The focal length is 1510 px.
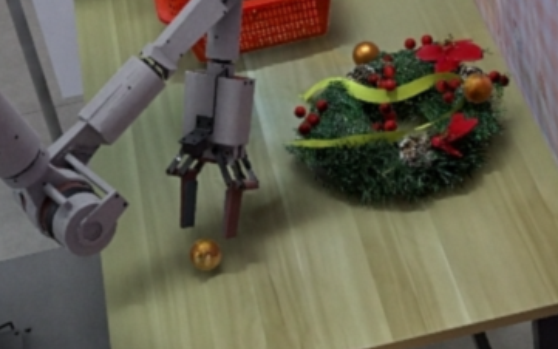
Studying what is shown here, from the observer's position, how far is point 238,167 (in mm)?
1857

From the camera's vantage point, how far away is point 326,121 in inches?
77.69

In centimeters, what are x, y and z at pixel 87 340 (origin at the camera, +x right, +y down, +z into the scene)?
(-29.7, 25.8, 233.9)

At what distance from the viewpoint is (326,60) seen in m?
2.209

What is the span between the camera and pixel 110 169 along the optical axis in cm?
209.0

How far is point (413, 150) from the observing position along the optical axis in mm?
1903

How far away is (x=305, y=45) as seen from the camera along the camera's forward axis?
2250mm

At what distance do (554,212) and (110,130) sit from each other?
1.834 ft

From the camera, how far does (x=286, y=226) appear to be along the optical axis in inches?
76.07

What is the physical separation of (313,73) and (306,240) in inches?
14.45

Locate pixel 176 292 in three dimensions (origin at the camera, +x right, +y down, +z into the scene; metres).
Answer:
(-0.126, 0.146, 1.868)

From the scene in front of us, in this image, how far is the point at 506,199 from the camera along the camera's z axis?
1.902m

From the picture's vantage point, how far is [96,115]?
5.707ft

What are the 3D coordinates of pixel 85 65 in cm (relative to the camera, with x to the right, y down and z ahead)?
(-29.4, -16.6, 230.6)

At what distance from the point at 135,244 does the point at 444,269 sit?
16.09 inches
